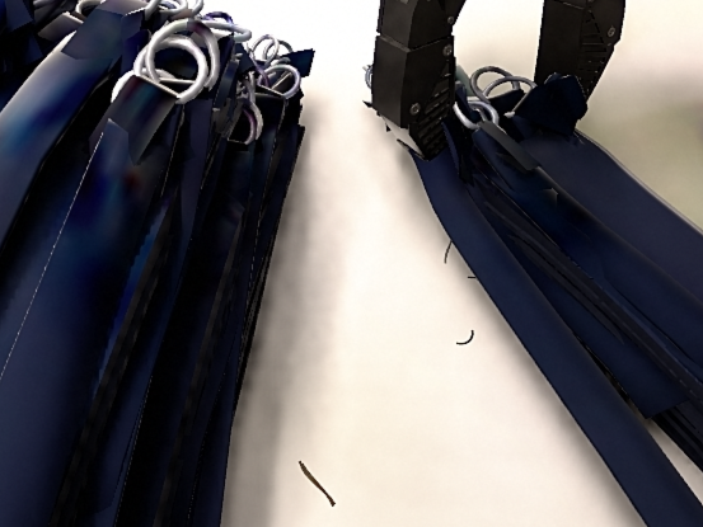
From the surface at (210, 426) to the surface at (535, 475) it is 0.120 m.
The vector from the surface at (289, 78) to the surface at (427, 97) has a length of 0.093 m.
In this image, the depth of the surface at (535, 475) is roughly 0.223 m.
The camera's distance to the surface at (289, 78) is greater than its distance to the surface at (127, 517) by 0.157 m.
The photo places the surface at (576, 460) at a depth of 0.227 m.
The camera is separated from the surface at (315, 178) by 0.313 m.
